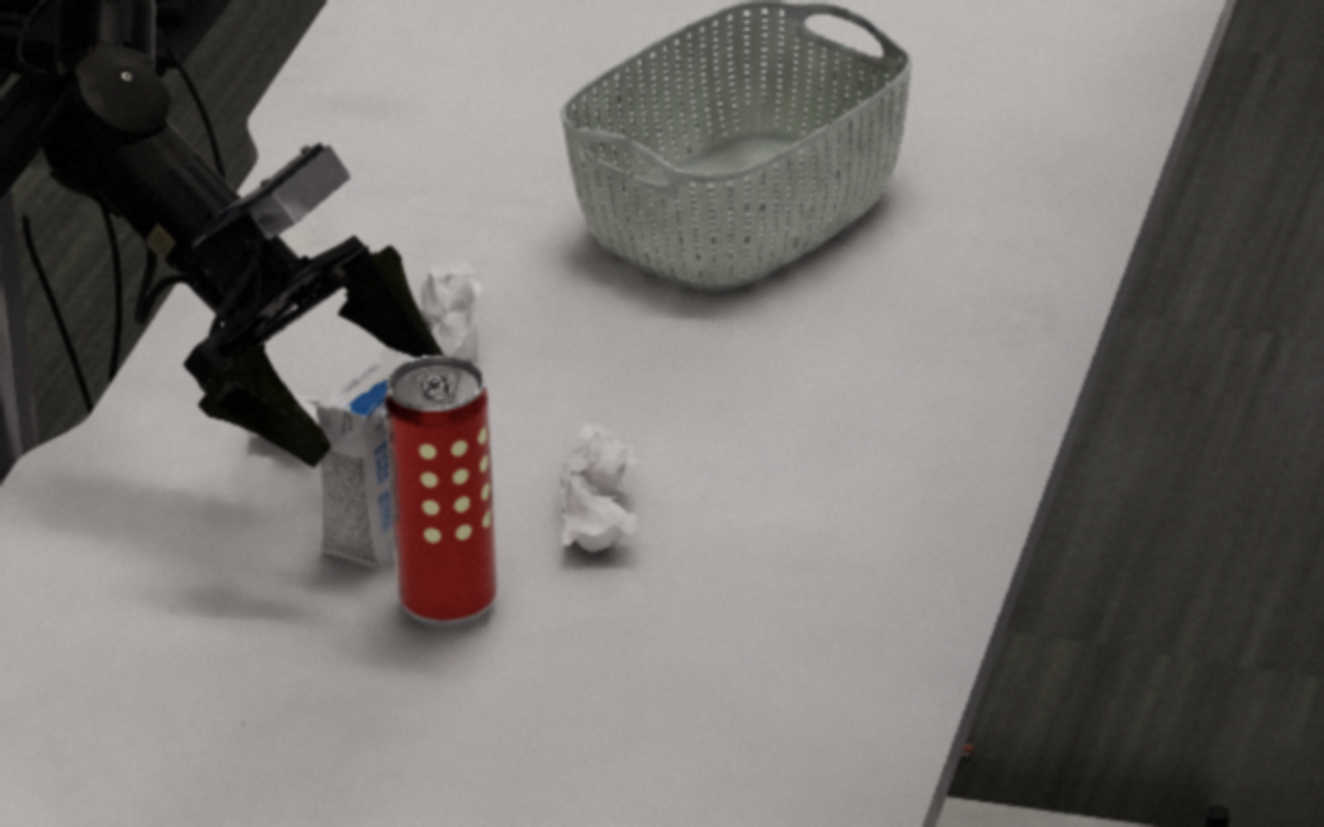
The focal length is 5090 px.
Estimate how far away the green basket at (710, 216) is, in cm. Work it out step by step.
Real size ≈ 23.4 cm
Edges: (587, 224), (908, 52)
Size in the image = sqrt((908 - 587)^2 + (224 - 52)^2) = 364 px
Depth = focal length * real size / size in the image = 5090 * 23.4 / 364 = 327.2 cm
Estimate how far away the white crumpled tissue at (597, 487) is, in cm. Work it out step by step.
Real size ≈ 3.7 cm
Edges: (561, 489), (624, 486)
Size in the image = sqrt((624 - 561)^2 + (489 - 486)^2) = 63 px
Depth = focal length * real size / size in the image = 5090 * 3.7 / 63 = 298.9 cm
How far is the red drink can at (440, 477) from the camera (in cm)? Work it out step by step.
Real size ≈ 15.4 cm
Edges: (434, 355), (448, 626)
Size in the image = sqrt((448 - 434)^2 + (626 - 355)^2) = 271 px
Depth = focal length * real size / size in the image = 5090 * 15.4 / 271 = 289.2 cm
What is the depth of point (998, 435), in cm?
301.2
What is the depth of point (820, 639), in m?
2.842
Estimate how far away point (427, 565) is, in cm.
283.4
